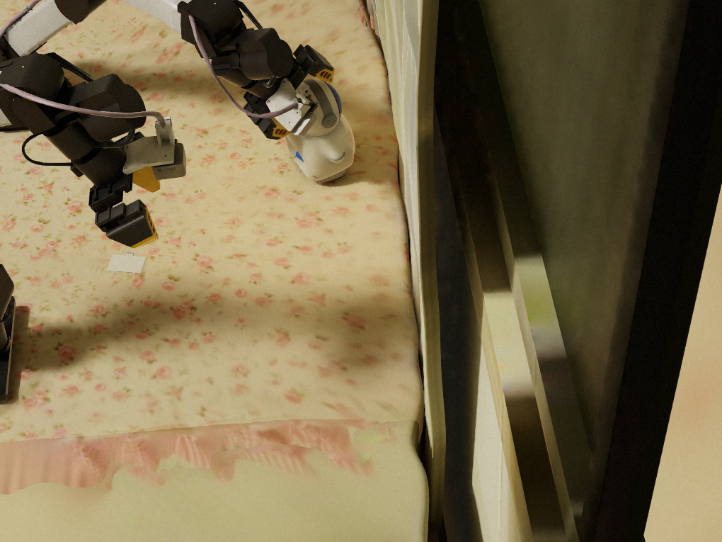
Prompt: The surface at (297, 292) is less than 1.2m from camera, true? Reply YES or NO.
Response: NO

Prompt: What's the distance from my viewpoint to the white battery cover near (133, 266) (metres)? No need to be exact. Answer in a sentence.
Response: The depth is 2.4m.

Prompt: Range to the surface at (414, 532) (metres)? No need to be exact. Tell me briefly.
Response: Somewhere near 2.0m.

Prompt: Which is nearer to us in this shot, the surface at (109, 61) or the surface at (36, 330)? Tell me briefly.
Response: The surface at (36, 330), I think.

Prompt: Where along the depth axis is the surface at (121, 334), counting from the camera (metres)? No need to be exact. Tell me briefly.
Response: Approximately 2.3m.

